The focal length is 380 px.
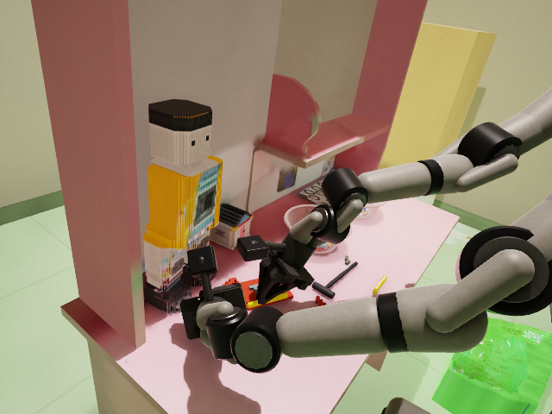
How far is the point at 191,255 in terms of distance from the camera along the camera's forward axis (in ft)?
1.946

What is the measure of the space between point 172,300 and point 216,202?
192 mm

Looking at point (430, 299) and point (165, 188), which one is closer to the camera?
point (430, 299)

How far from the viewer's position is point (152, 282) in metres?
0.671

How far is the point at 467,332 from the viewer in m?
0.368

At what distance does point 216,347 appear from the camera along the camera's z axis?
1.606ft

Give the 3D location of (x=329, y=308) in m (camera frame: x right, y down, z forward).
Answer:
(0.062, 0.117, 0.434)

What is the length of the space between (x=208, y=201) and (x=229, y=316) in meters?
0.218

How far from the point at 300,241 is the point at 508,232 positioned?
1.082ft

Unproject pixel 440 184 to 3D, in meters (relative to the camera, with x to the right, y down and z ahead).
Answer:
(0.282, -0.039, 0.647)

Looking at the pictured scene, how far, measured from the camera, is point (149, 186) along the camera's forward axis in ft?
1.953

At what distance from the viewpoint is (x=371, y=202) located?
2.075 feet

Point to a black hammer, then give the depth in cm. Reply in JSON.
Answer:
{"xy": [327, 292], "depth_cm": 76.0}

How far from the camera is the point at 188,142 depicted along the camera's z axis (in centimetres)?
56.2

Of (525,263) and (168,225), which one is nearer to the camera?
(525,263)

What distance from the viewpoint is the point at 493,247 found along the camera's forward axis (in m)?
0.373

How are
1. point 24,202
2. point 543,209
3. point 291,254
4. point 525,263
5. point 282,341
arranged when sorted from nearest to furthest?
point 525,263
point 543,209
point 282,341
point 291,254
point 24,202

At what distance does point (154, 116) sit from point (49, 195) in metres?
1.979
